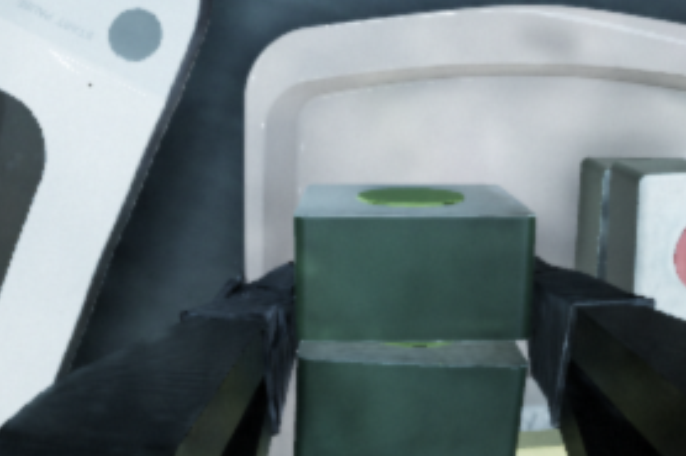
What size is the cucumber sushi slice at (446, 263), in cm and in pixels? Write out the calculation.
Physical size ~ 3.7 cm
Opposite edges: (293, 263), (534, 263)
Apparent size = 534 - 293 = 241 px
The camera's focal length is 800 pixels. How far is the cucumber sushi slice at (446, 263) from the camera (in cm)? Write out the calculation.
Distance = focal length * physical size / apparent size = 800 * 3.7 / 241 = 12.3 cm
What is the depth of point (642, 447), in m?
0.112
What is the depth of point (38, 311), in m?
0.186
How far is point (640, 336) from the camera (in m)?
0.099
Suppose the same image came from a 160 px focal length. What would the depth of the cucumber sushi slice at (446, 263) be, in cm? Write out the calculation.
Distance = focal length * physical size / apparent size = 160 * 3.7 / 241 = 2.5 cm
